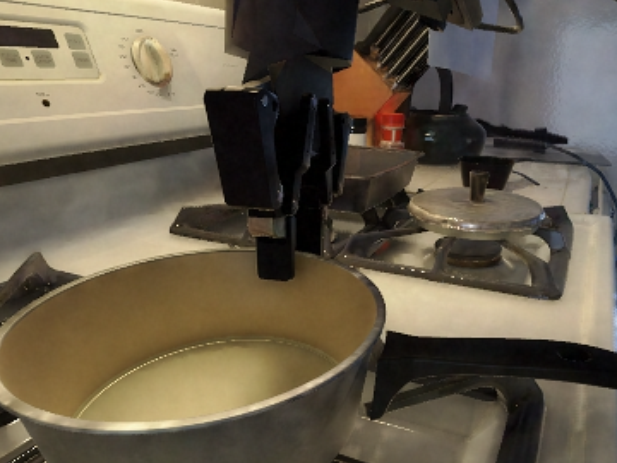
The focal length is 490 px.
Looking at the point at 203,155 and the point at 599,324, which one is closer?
the point at 599,324

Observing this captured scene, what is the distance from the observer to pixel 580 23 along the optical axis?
1.202 m

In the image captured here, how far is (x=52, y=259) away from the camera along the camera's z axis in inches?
21.79

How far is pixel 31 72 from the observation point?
20.52 inches

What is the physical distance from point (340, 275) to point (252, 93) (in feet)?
0.354

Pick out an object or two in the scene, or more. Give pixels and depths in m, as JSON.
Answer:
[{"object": "burner grate", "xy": [547, 283], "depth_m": 0.412}, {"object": "silver pot lid", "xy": [449, 206], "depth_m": 0.525}]

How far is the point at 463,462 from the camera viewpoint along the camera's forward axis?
270 mm

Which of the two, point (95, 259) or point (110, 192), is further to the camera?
point (110, 192)

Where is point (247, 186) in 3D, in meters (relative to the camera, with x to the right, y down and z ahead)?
(-0.027, -0.021, 0.253)

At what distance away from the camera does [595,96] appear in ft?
4.007

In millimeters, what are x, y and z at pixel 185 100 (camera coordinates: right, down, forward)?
(-144, -162, 665)

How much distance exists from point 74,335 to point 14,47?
1.176 feet

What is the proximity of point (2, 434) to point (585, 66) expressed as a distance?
1399mm

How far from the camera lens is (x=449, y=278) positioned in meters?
0.454

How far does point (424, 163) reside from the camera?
978 mm

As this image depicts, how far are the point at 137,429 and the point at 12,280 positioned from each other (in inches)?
12.77

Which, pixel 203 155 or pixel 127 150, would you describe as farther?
pixel 203 155

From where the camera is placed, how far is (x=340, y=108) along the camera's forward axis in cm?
90.6
